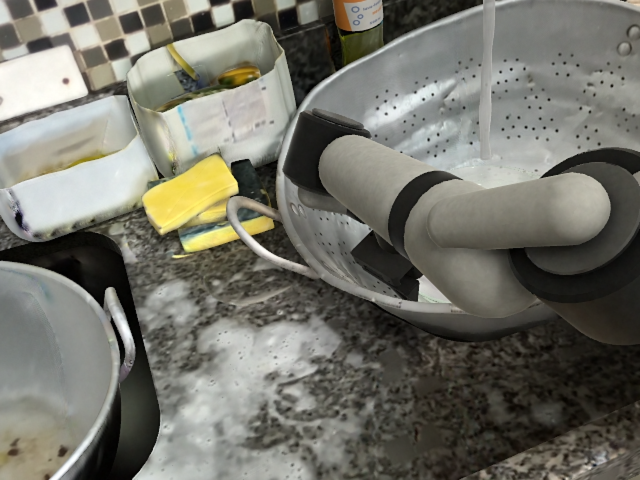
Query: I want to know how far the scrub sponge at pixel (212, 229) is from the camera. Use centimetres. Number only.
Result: 80.0
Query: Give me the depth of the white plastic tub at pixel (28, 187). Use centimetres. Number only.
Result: 79.0
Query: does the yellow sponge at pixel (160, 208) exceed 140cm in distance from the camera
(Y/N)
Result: N
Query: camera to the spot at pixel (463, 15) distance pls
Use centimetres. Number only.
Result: 90.1
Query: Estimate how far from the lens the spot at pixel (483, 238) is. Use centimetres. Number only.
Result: 38.0
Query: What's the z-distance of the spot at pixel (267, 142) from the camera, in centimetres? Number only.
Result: 86.4
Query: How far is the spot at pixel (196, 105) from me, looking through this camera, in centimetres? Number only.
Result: 79.5
